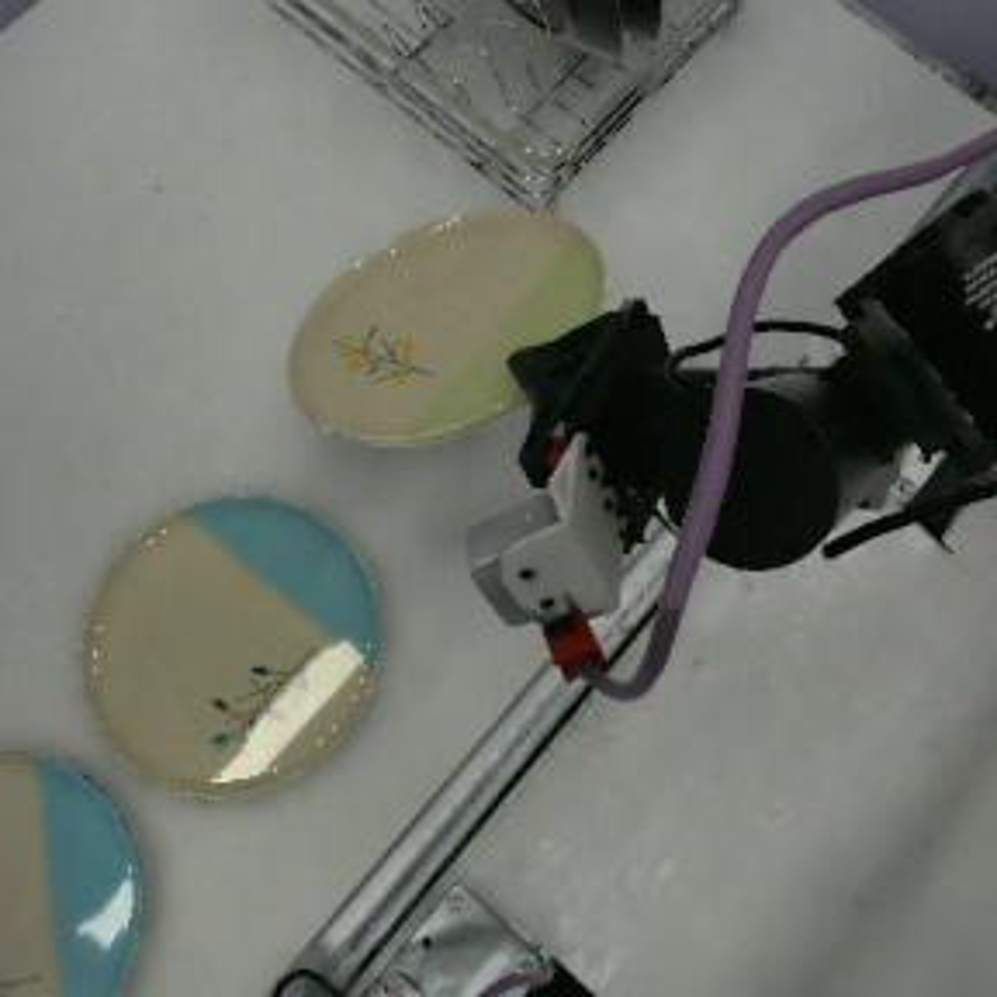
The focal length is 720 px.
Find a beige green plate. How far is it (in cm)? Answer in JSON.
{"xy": [399, 361], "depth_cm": 44.7}
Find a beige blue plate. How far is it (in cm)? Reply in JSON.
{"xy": [212, 617], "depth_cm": 52.0}
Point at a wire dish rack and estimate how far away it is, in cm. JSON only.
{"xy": [372, 39], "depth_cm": 50.7}
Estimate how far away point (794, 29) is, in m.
0.65
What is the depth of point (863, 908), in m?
0.50
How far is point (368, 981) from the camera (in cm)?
48.3
